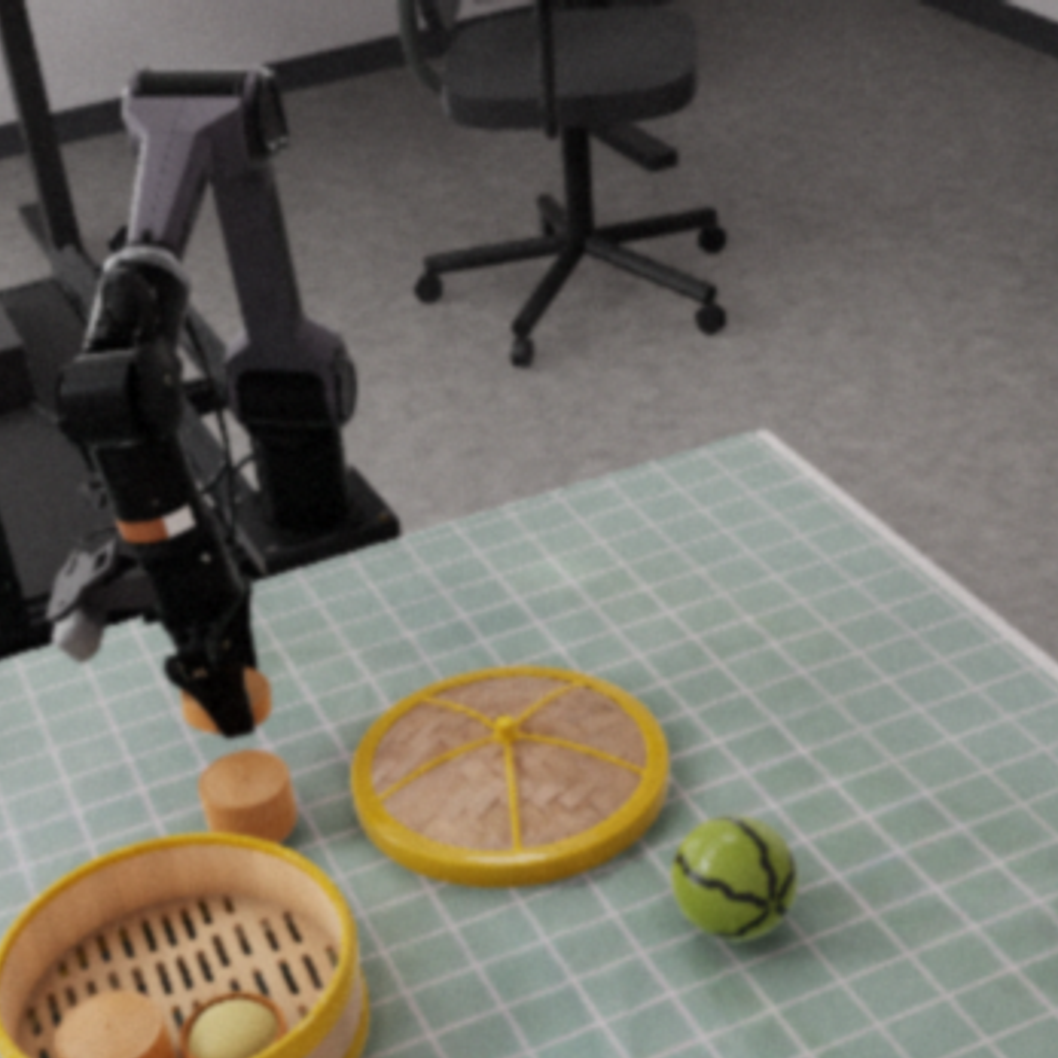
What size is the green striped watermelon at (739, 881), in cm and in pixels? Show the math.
True span: about 7.5 cm
Edge pixels: (690, 832), (780, 922)
Span in the image = sqrt((780 - 690)^2 + (922 - 832)^2) = 127 px
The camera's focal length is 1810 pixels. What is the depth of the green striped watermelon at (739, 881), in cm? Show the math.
Distance = focal length * true span / span in the image = 1810 * 7.5 / 127 = 106.9 cm
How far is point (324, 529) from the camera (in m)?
1.54
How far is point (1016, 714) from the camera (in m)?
1.26
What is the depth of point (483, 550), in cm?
149.2
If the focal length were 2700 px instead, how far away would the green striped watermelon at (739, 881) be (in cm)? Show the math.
Distance = focal length * true span / span in the image = 2700 * 7.5 / 127 = 159.4 cm
